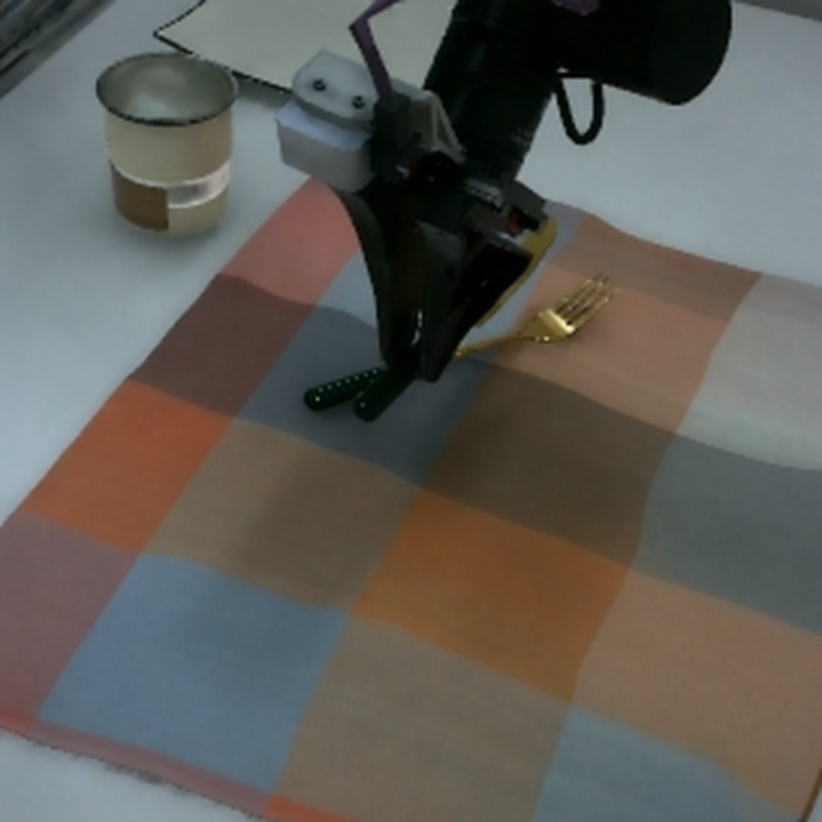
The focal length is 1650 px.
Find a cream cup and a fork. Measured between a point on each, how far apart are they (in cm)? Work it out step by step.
Cream cup: at (155, 194), depth ≈ 93.5 cm
Fork: at (558, 326), depth ≈ 91.3 cm
Difference in the image plane ≈ 24.1 cm
Depth difference = 93.5 - 91.3 = 2.2 cm
Distance = √(difference in the image plane² + depth difference²) = √(24.1² + 2.2²) = 24.2 cm
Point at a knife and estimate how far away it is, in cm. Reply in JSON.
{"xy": [395, 383], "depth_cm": 80.0}
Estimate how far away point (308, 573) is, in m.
0.768
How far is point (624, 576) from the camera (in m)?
0.782
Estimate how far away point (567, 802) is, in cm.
68.5
